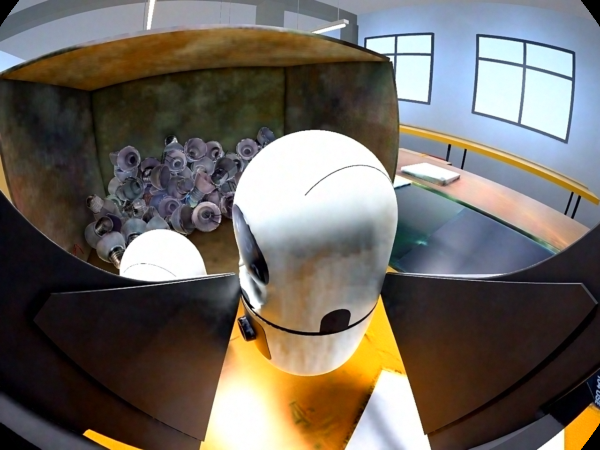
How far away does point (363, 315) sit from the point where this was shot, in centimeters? 9.4
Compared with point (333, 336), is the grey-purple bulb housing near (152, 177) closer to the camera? no
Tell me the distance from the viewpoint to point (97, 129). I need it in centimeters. 35.4
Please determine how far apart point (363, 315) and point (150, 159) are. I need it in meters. 0.483
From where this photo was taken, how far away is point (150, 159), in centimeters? 41.6
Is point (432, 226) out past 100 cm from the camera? no
